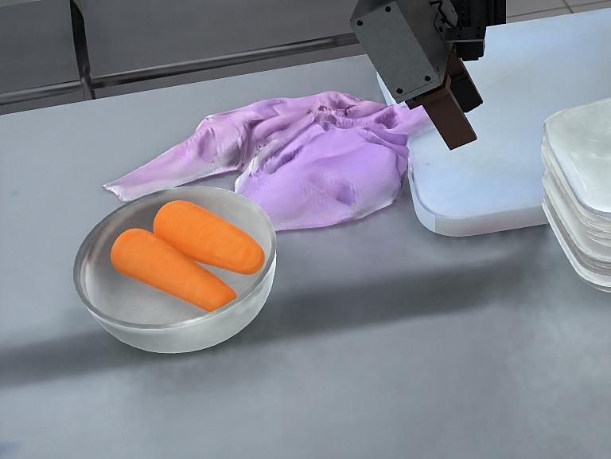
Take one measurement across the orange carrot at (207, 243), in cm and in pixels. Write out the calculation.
True size: about 4.6 cm
Endpoints: (197, 262), (221, 218)
Size in the image = sqrt((221 - 197)^2 + (262 - 218)^2) = 50 px
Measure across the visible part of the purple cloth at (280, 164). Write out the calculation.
True size: about 33.5 cm
Endpoints: (104, 188), (408, 147)
Size in the image = sqrt((408 - 104)^2 + (188 - 147)^2) = 307 px
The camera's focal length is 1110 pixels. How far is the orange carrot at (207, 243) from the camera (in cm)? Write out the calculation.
Distance = focal length * true size / size in the image = 1110 * 4.6 / 50 = 102.1 cm
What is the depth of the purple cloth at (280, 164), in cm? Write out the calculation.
Distance = focal length * true size / size in the image = 1110 * 33.5 / 307 = 121.1 cm
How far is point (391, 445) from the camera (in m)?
0.904
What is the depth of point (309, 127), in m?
1.197
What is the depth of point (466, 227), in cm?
108.0
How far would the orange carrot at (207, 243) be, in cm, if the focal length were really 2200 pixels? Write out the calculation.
Distance = focal length * true size / size in the image = 2200 * 4.6 / 50 = 202.4 cm
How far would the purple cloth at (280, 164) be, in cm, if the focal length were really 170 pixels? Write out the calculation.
Distance = focal length * true size / size in the image = 170 * 33.5 / 307 = 18.6 cm
